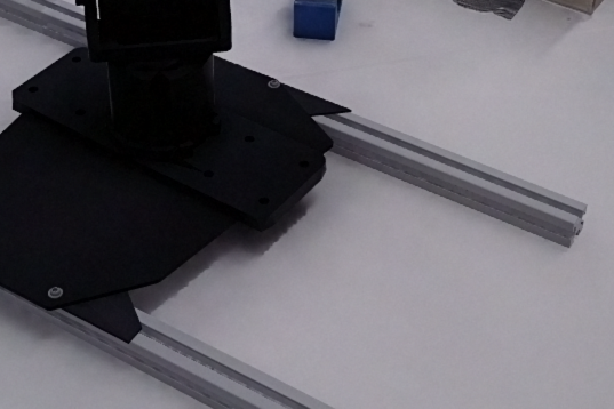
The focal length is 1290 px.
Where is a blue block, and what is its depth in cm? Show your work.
Location: (308, 24)
Opposite edges: (293, 16), (339, 17)
Size in pixels = √((339 - 293)² + (17 - 16)²) = 46 px
Actual size ≈ 3.3 cm
Distance from the camera = focal length · actual size / size in pixels = 1290 · 3.3 / 46 = 92.5 cm
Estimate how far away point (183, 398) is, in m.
0.659
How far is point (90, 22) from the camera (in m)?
0.723
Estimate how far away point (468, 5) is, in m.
0.959
